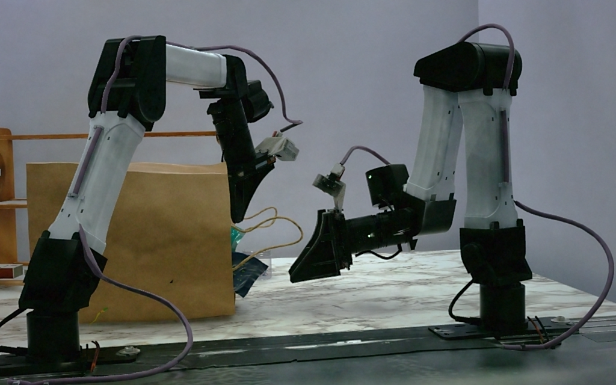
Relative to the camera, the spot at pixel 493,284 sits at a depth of 104 centimetres.
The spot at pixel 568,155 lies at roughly 149 centimetres from the camera.
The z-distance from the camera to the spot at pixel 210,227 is 113 centimetres.
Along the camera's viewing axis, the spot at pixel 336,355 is 98 centimetres out.
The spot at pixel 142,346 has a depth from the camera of 103 centimetres.
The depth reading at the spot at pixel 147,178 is 116 centimetres.
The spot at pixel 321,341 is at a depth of 104 centimetres.
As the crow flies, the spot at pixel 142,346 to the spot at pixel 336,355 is 26 centimetres.
